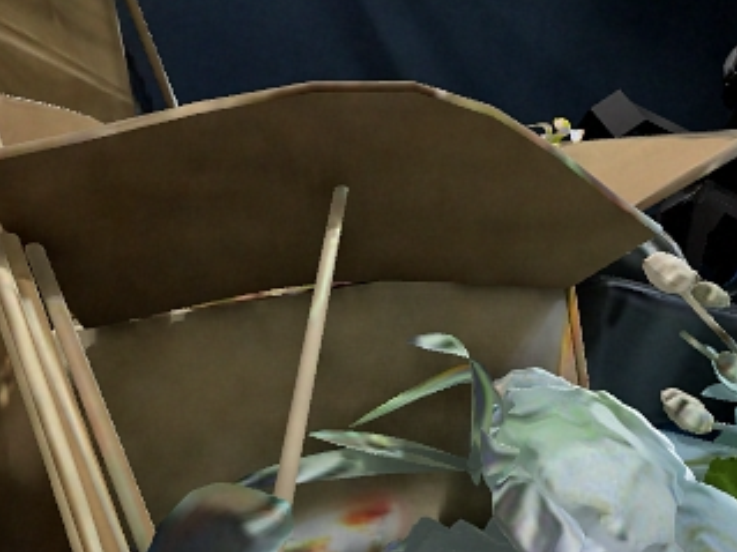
How far does the camera sit from the white artificial flower seen at (574, 476)?
16.3 centimeters.
Not the pixel distance, the real one: how far is the spot at pixel (689, 139) from the white artificial flower seen at (574, 476)?
15.4 centimeters.
What is the true 3D distance from the spot at pixel (574, 54) to the spot at pixel (132, 278)?
47.5 centimeters.
Depth reading at the spot at pixel (537, 86)?
54.6 centimeters.
Estimate the true distance between the spot at pixel (537, 86) and the spot at pixel (347, 151).
43.7 centimeters.
Could you figure out which of the spot at pixel (574, 54) and the spot at pixel (132, 278) is farther away?
The spot at pixel (574, 54).
Would the spot at pixel (209, 539) be farther from the viewpoint than the spot at pixel (689, 139)? Write 1 for yes and 0 for no.
0
distance camera the spot at pixel (153, 280)
18.4 centimeters.
